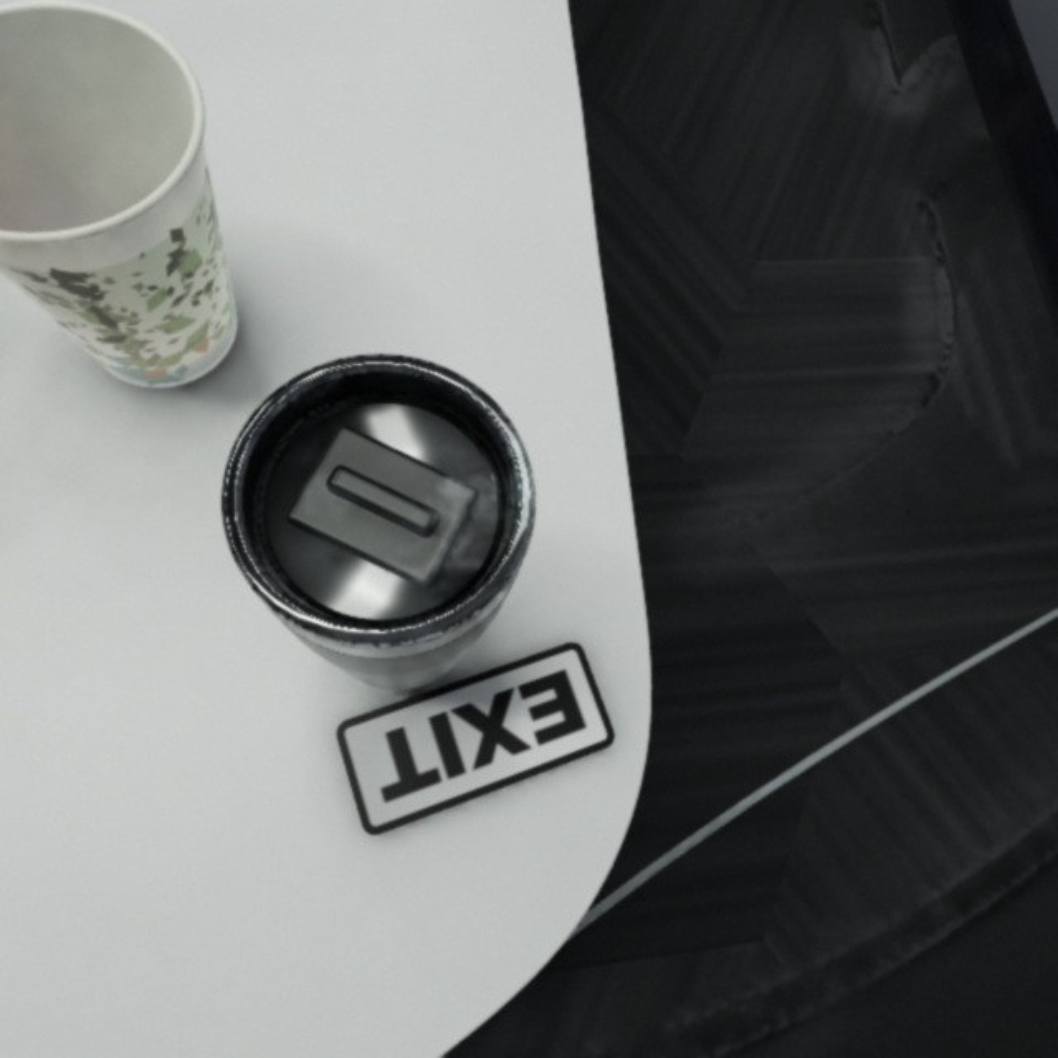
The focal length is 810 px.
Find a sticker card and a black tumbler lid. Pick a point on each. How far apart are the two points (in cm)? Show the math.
Sticker card: at (505, 705), depth ≈ 31.0 cm
Black tumbler lid: at (338, 478), depth ≈ 18.8 cm
Difference in the image plane ≈ 8.7 cm
Depth difference = 31.0 - 18.8 = 12.2 cm
Straight-line distance = √(difference in the image plane² + depth difference²) = √(8.7² + 12.2²) = 15.0 cm
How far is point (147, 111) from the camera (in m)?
0.279
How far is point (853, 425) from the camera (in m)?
1.174
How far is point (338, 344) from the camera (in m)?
0.351
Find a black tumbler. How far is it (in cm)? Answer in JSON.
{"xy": [402, 658], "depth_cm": 19.2}
